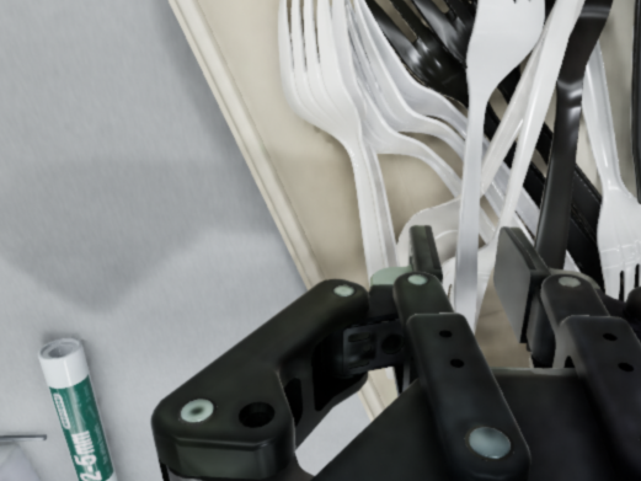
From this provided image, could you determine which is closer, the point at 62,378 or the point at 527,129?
the point at 527,129

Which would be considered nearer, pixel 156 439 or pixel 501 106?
pixel 156 439

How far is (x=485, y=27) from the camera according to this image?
6.02 inches

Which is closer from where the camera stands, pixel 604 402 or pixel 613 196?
pixel 604 402

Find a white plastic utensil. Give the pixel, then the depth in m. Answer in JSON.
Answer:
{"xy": [489, 167], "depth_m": 0.179}

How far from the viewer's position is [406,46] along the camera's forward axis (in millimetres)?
166

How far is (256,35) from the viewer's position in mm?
166

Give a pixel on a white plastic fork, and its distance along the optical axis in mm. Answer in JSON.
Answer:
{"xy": [320, 95], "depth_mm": 163}

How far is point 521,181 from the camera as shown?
177 millimetres

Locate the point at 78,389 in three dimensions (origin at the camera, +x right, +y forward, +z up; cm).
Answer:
(-11.2, 24.8, -7.0)

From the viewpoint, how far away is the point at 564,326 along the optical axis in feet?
0.337

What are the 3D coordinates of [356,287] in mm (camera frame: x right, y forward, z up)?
(9, 124, -11)

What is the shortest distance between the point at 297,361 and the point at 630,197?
15.4 cm

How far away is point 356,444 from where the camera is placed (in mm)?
82

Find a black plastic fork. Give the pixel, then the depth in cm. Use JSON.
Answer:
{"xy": [443, 80], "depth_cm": 17.1}

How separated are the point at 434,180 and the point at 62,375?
18.8 cm

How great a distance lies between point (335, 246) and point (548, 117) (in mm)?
92

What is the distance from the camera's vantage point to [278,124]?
0.169m

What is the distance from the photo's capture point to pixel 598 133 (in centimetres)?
18.6

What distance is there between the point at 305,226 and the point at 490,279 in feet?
0.299
